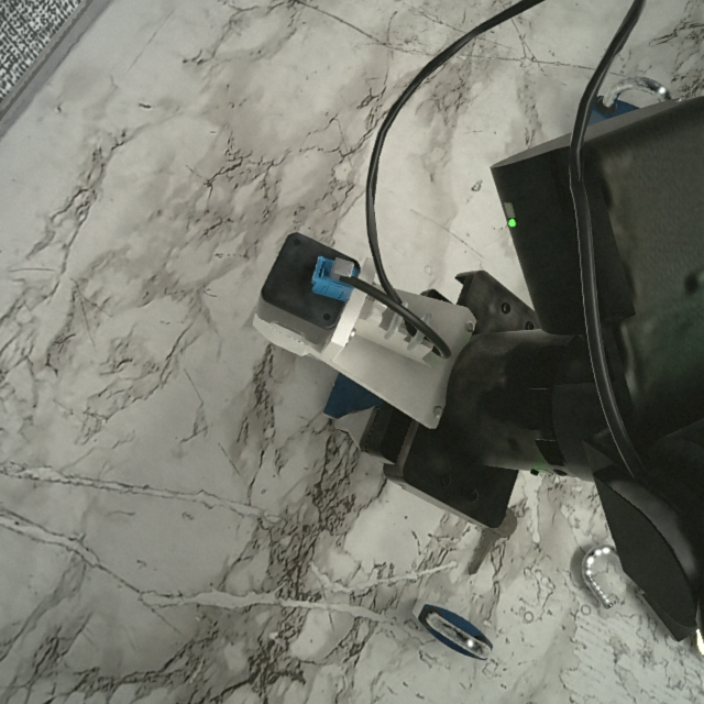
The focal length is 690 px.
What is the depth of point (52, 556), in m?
0.379
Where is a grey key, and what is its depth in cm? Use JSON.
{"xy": [491, 534], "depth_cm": 37.7}
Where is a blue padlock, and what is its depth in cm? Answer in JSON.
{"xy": [454, 631], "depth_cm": 30.8}
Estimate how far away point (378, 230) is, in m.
0.427
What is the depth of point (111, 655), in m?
0.366
